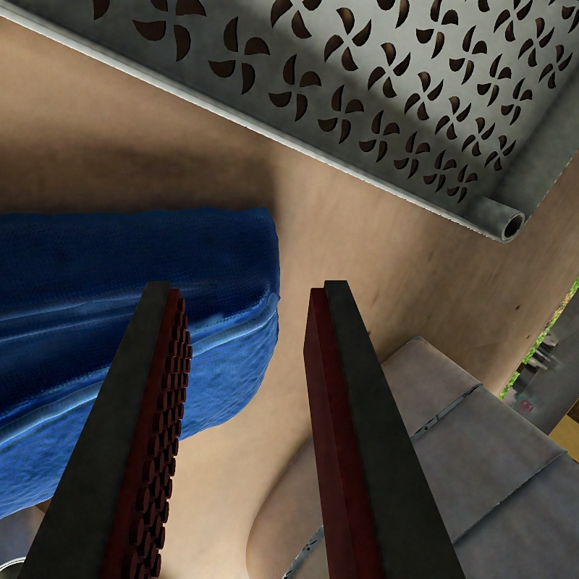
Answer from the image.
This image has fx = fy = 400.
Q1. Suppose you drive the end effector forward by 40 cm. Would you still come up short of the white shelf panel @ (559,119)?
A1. no

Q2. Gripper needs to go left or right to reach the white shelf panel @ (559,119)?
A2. right

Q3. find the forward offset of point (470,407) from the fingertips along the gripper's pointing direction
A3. about 7.1 cm

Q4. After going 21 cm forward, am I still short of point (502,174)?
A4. no

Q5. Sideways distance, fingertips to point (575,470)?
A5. 16.2 cm right

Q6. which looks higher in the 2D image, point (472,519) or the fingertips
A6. the fingertips

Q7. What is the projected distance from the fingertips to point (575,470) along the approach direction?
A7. about 2.9 cm

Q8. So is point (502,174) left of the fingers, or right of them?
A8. right

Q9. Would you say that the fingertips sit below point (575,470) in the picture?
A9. no

